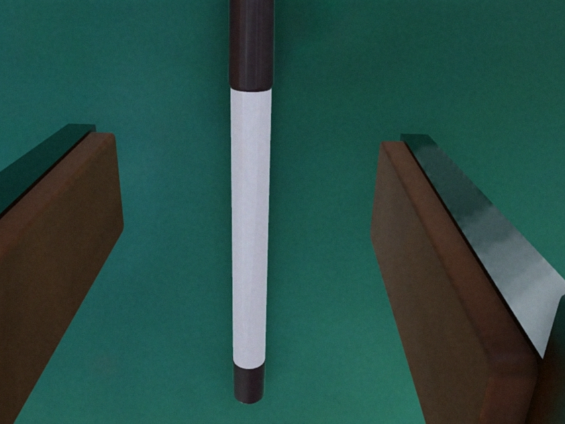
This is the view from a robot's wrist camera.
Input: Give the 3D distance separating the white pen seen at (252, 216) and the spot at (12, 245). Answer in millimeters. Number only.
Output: 74
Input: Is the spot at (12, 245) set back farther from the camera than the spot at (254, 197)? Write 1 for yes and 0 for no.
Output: 0
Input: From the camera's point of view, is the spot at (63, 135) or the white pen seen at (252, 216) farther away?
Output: white pen seen at (252, 216)
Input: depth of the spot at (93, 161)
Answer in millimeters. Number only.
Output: 68
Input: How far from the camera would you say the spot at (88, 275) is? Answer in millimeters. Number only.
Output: 68
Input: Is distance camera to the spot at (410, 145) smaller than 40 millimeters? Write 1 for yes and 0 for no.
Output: 0
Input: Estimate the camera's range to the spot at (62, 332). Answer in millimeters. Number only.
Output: 60
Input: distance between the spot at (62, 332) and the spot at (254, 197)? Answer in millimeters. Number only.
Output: 63
